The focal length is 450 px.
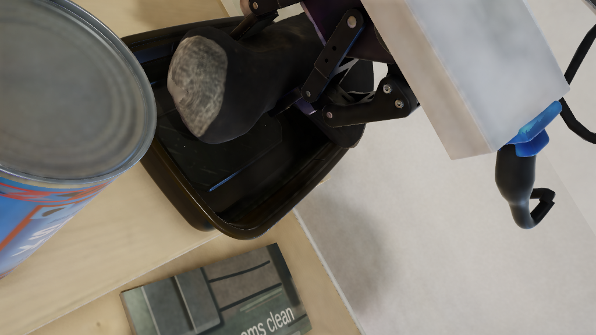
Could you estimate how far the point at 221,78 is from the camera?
0.25 m

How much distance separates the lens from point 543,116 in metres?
0.13

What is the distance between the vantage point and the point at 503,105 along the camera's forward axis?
12.5cm

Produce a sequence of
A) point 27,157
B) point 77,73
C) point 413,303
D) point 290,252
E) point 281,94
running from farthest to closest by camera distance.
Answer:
point 413,303 > point 290,252 > point 281,94 > point 77,73 > point 27,157

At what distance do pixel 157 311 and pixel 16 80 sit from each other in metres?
0.19

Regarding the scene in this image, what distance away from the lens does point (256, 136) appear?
386 millimetres

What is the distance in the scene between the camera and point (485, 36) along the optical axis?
0.13 m

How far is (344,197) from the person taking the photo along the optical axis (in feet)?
1.79

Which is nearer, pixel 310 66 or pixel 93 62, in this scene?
pixel 93 62

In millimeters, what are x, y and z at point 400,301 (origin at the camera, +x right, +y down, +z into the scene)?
(121, 158, 527)

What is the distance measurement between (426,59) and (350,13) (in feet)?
0.37

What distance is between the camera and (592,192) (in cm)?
40.7

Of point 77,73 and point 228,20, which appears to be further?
point 228,20

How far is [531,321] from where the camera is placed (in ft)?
1.49

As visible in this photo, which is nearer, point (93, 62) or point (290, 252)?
point (93, 62)

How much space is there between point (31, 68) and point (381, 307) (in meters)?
0.49

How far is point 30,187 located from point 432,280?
45.7 cm

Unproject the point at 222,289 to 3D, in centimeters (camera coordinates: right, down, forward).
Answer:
(-5.6, 9.1, 33.2)

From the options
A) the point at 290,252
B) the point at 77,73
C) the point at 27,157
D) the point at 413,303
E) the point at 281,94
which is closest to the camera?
the point at 27,157

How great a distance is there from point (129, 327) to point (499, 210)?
0.36 metres

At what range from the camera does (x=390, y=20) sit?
5.03 inches

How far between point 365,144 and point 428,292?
0.599 ft

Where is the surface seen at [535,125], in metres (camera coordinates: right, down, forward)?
(0.067, -0.012, 0.127)
